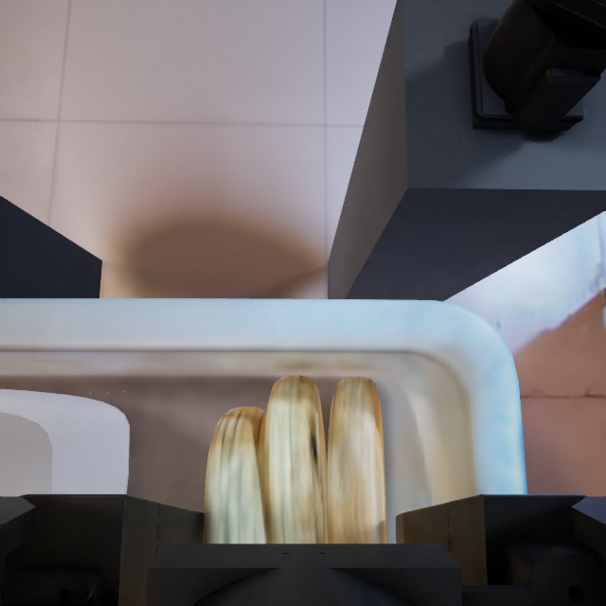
distance camera the surface at (490, 336)
a) 6 inches
b) 3 inches
c) 1 inch
Answer: a)
Could you check if the surface at (43, 375) is closer to the camera than 20 inches?
a) No
b) Yes
Answer: b)
Does the gap between the lens and the surface at (371, 594) exceed 4.2 inches?
a) No
b) Yes
Answer: a)
If I'm looking through this camera, how far away is the surface at (464, 60)?
a) 4 inches
b) 7 inches
c) 3 inches
d) 12 inches
Answer: d)
Could you estimate how far the surface at (119, 348) is from the camera?
a) 6 inches
b) 14 inches
c) 9 inches
Answer: a)
